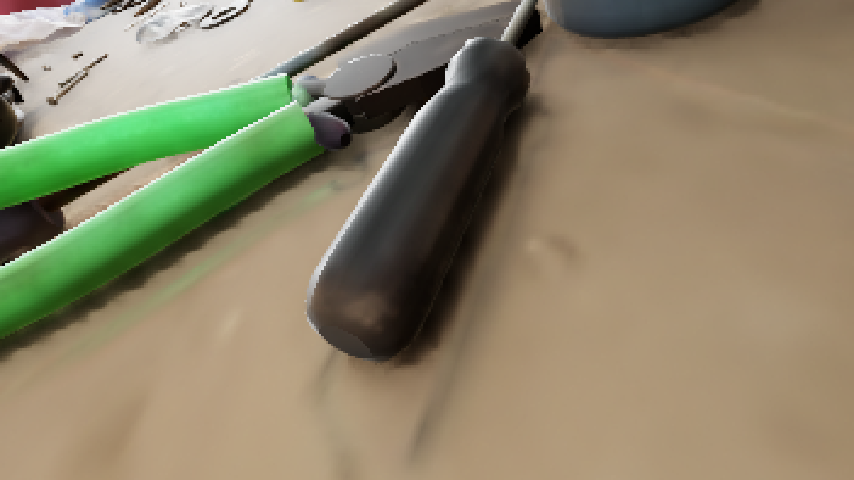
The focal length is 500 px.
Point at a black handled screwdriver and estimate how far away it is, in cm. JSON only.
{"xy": [485, 79], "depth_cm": 12.3}
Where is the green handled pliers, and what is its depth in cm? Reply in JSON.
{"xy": [234, 140], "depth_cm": 14.3}
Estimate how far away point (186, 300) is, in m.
0.128
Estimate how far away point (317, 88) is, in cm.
16.2
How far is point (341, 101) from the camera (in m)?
0.153
